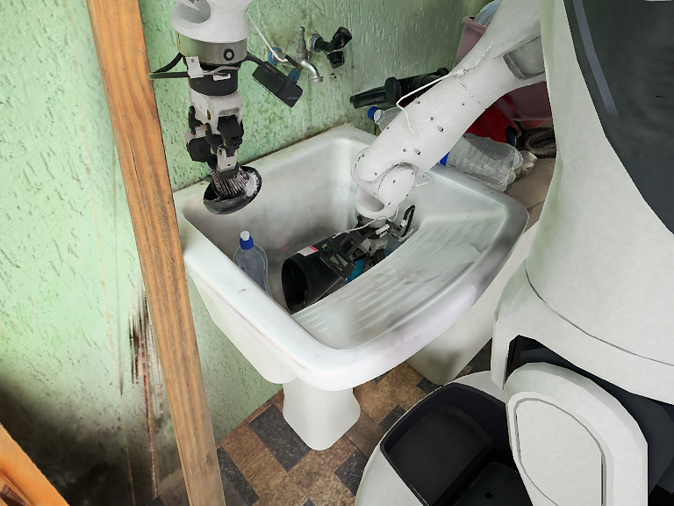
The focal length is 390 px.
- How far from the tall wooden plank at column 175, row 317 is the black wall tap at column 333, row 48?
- It comes to 53.9 cm.
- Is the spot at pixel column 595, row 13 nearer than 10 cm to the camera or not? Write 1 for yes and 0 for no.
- 0
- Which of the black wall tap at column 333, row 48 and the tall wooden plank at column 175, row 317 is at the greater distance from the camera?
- The black wall tap sits farther back.
